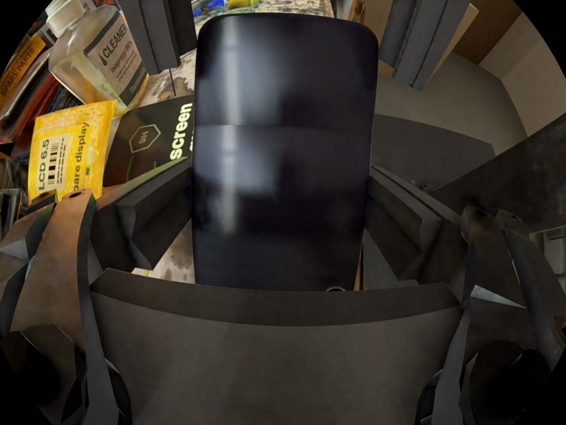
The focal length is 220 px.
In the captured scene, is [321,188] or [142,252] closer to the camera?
[142,252]

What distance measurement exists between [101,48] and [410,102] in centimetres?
139.1

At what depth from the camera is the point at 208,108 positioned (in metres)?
0.075

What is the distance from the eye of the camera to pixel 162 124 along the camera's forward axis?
129mm

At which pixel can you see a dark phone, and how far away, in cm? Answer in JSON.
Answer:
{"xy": [309, 144], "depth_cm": 8.0}

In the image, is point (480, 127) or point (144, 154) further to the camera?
point (480, 127)

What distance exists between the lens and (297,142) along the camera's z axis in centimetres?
8.0

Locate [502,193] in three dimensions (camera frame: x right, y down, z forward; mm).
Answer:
(357, -31, 218)

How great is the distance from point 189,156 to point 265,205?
0.072 meters

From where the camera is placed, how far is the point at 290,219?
0.278 ft

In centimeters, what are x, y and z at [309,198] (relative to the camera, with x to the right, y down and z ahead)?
(1.0, -0.5, 8.3)

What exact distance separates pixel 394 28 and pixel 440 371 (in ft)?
0.303

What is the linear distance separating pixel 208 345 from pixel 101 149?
137mm

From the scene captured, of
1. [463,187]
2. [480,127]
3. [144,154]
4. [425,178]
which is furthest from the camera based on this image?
[480,127]

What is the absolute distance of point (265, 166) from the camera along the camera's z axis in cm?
8.1

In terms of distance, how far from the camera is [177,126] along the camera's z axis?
5.05 inches

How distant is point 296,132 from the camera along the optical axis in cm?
7.9

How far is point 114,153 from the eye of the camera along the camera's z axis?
12.6cm
